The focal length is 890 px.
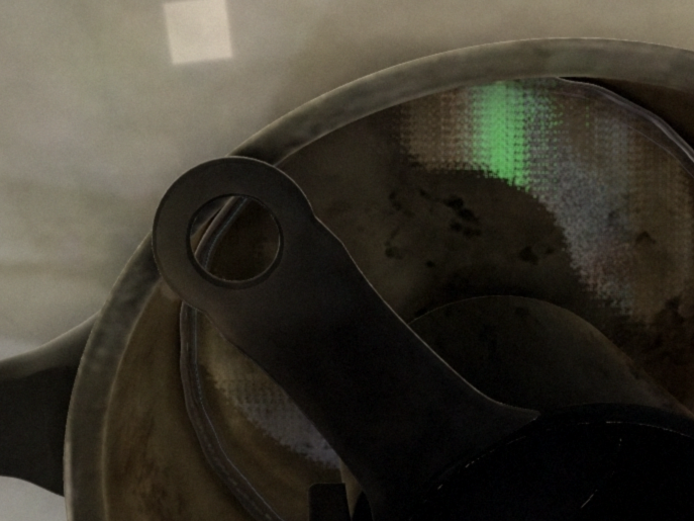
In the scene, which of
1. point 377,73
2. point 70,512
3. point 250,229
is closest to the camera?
point 377,73

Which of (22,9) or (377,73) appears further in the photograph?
(22,9)

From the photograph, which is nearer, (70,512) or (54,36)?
(70,512)

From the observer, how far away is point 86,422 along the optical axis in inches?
6.01

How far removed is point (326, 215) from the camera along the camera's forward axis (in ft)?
0.66

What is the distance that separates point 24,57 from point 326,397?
101 mm

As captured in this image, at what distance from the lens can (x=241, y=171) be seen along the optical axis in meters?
0.13

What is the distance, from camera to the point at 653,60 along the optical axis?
0.14 metres

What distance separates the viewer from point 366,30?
0.19 m

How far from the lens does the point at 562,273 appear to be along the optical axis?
209mm

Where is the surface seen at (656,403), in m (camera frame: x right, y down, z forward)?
(0.052, 0.024, 0.154)

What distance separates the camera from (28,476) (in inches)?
6.68

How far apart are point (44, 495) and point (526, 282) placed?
5.14 inches

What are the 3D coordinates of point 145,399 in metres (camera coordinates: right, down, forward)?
(-0.042, 0.029, 0.186)

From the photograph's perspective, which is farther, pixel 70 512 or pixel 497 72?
pixel 70 512

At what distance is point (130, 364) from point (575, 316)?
9.7 centimetres

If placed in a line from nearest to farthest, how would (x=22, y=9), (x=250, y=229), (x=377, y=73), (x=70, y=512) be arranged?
1. (x=377, y=73)
2. (x=70, y=512)
3. (x=22, y=9)
4. (x=250, y=229)

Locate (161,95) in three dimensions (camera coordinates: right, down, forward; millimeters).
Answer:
(-40, -36, 189)

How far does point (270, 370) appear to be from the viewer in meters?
0.14

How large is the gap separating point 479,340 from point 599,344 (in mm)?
24

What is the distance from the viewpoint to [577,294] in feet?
0.69

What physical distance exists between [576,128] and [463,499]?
91 mm
